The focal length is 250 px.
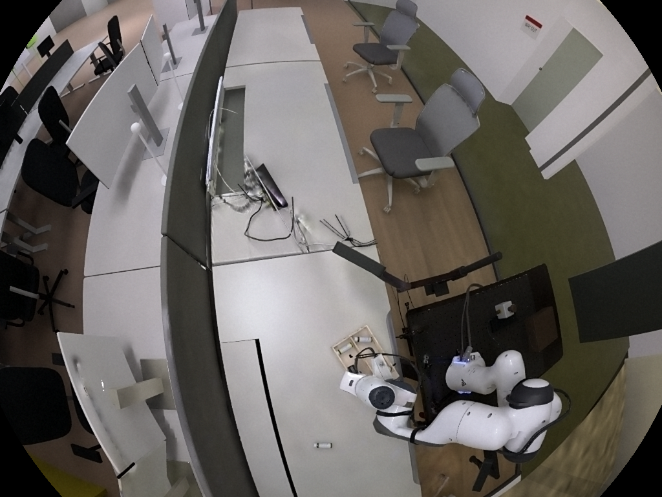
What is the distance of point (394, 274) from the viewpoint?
193.6 cm

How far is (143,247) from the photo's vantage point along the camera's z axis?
1016 mm

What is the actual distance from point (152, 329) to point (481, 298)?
1606 millimetres

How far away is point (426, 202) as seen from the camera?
221.1 centimetres

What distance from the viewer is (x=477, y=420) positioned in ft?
1.27

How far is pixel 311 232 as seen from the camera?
1170 mm

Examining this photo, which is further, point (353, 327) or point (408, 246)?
point (408, 246)

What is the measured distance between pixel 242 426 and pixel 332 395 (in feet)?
1.38

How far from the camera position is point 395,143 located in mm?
1807

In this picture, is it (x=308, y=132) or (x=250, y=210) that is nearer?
(x=250, y=210)

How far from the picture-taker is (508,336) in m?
1.08

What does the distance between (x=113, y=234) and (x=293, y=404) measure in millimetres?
1253

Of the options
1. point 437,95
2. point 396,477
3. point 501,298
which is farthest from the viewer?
point 437,95

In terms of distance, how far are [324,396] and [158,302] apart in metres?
0.85

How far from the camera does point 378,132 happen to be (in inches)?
71.58

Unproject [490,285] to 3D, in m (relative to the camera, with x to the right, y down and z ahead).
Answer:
(0.864, 0.198, 1.170)

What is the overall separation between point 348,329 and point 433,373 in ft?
1.47

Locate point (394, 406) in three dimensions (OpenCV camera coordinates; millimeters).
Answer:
(183, 454, 611)

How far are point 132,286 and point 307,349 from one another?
894 millimetres

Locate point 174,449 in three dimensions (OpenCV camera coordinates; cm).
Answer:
(-72.0, 92.2, 73.5)

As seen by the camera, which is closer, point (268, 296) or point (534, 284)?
point (268, 296)

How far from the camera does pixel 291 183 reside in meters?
1.24

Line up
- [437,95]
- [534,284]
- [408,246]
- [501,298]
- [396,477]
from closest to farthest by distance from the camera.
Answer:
1. [396,477]
2. [501,298]
3. [534,284]
4. [437,95]
5. [408,246]
